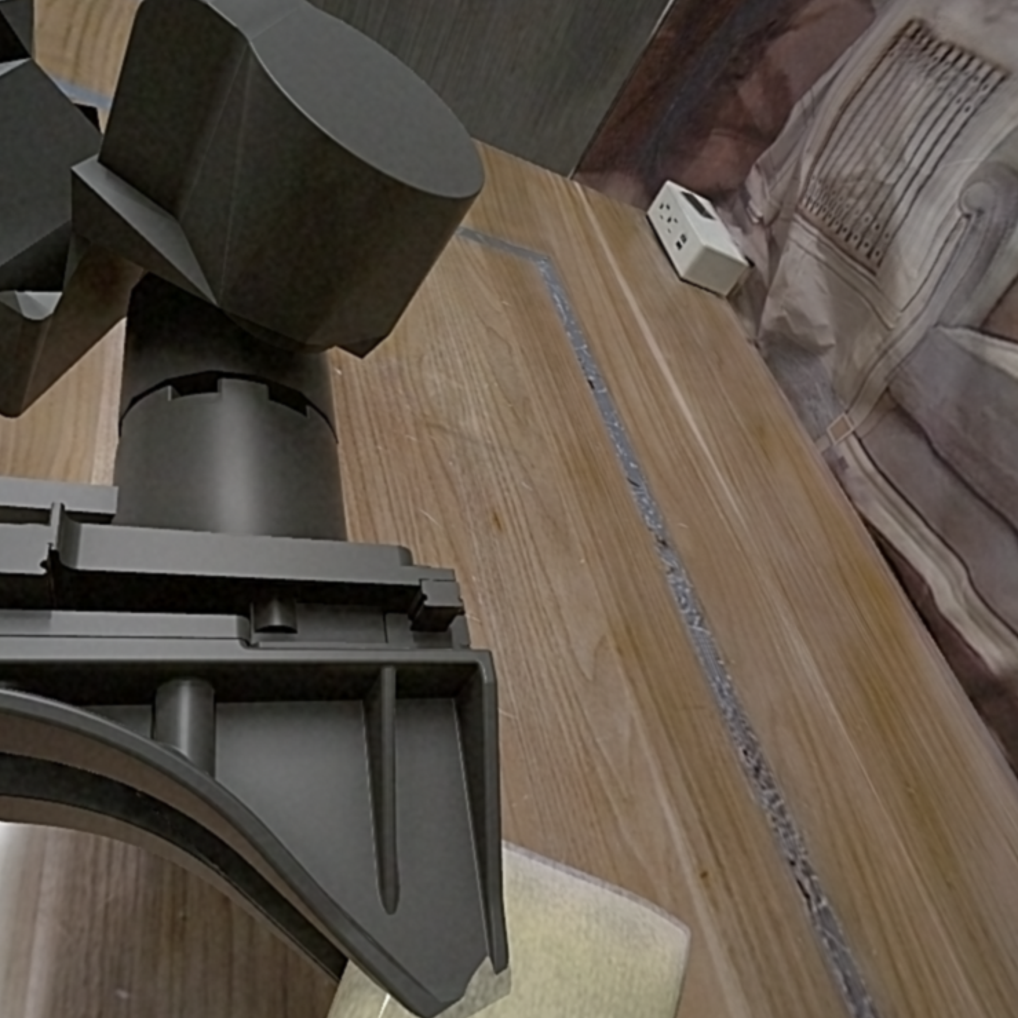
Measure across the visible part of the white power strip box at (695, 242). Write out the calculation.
Physical span ~ 15.6 cm
Edge pixels: (661, 188), (727, 293)
Apparent span = sqrt((727 - 661)**2 + (293 - 188)**2) = 124 px
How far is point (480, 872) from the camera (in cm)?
16.3
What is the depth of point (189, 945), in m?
0.28
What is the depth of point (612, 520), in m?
0.55
